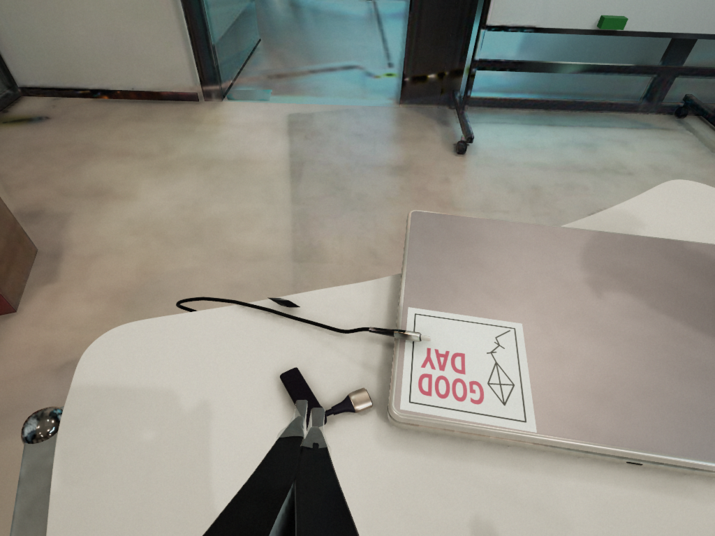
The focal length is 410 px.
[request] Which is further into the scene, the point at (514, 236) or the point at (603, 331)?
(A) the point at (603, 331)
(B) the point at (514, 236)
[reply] (B)
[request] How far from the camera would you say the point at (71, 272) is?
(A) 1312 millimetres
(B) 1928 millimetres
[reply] (A)
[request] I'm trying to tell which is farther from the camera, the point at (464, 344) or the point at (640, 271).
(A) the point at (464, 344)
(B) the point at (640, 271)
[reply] (B)
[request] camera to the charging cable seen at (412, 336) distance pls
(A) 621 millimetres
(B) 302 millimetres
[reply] (B)
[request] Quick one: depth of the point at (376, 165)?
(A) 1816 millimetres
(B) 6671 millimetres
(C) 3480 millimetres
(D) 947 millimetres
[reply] (A)
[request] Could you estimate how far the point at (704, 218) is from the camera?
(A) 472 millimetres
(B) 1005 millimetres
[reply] (A)
